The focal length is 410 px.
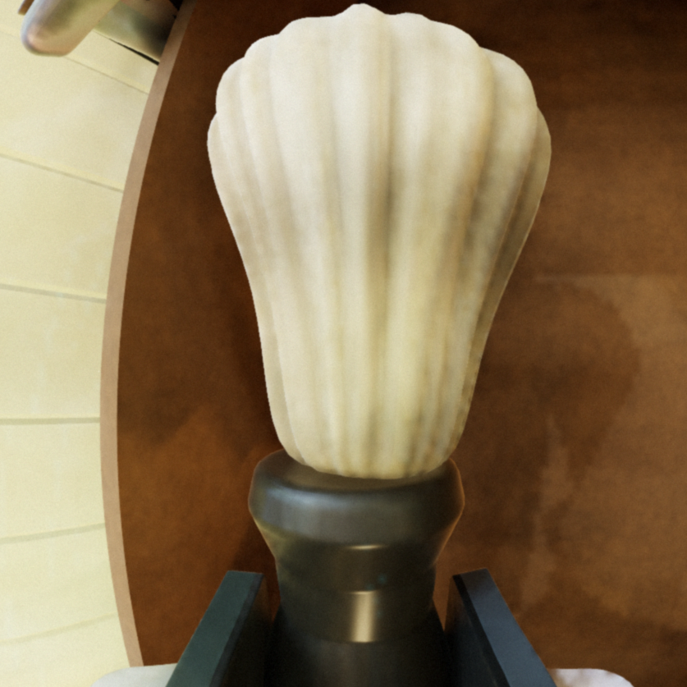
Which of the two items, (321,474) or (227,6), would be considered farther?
(227,6)

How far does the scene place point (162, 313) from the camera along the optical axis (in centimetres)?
7.6

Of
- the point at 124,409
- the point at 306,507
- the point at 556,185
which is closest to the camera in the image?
the point at 306,507

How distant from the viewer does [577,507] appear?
8.5 cm

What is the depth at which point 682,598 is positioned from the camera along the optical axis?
66mm

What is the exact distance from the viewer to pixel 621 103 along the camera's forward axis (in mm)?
81

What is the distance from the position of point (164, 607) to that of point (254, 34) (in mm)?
142

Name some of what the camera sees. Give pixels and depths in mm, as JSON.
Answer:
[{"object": "shaving brush", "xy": [362, 162], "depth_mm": 36}]

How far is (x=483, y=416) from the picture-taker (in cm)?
10.0

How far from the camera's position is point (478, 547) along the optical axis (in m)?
0.098

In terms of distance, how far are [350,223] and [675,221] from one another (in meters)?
0.089

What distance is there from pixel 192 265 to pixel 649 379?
106mm

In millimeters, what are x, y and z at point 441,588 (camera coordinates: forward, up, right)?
(102, -70, 28)

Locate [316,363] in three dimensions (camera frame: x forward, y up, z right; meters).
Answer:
(0.045, -0.002, -0.003)

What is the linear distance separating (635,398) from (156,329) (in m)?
0.106

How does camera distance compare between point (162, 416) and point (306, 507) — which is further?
point (162, 416)

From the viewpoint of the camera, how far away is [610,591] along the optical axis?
0.077 metres

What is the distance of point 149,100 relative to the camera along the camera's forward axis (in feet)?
0.238
